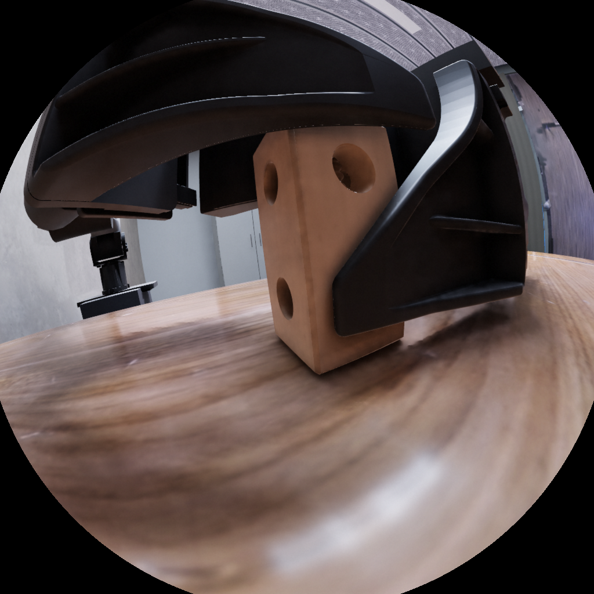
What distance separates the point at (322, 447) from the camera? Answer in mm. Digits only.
28

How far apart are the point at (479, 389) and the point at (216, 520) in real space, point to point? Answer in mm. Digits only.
50

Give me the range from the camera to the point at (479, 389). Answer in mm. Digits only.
30

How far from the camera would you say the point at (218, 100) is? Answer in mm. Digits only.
21

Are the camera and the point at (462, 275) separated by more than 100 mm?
No.

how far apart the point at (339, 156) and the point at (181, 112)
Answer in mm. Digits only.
39

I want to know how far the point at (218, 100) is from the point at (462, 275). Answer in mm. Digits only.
76

